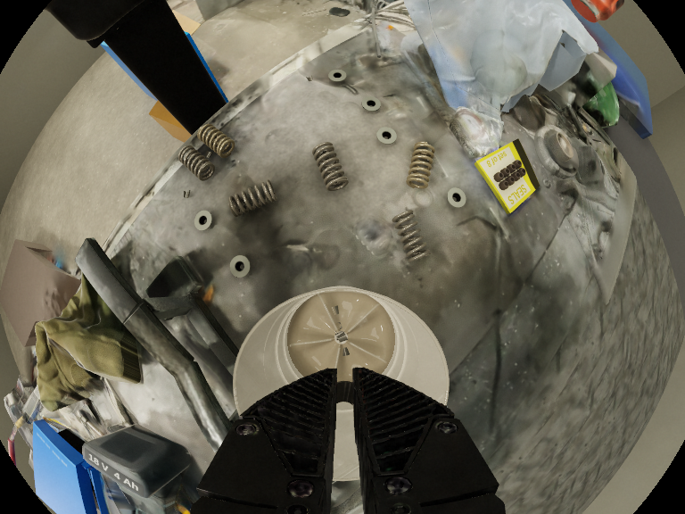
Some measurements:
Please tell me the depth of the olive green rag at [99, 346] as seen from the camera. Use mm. 216 millimetres
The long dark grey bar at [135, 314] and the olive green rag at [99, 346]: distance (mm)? 145 millimetres
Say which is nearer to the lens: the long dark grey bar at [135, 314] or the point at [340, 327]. the long dark grey bar at [135, 314]
